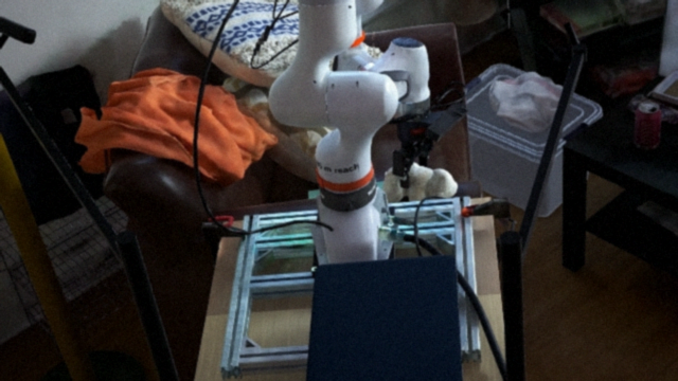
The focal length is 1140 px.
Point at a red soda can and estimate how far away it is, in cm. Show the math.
Position in the image: (645, 142)
Edges: (646, 150), (648, 101)
Size in pixels = sqrt((648 - 646)^2 + (150 - 101)^2) = 49 px
Real size ≈ 12.9 cm
Distance from the camera = focal length * real size / size in pixels = 1140 * 12.9 / 49 = 300.1 cm
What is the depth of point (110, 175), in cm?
265.2
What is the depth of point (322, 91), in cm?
219.5
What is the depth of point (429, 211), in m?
2.47
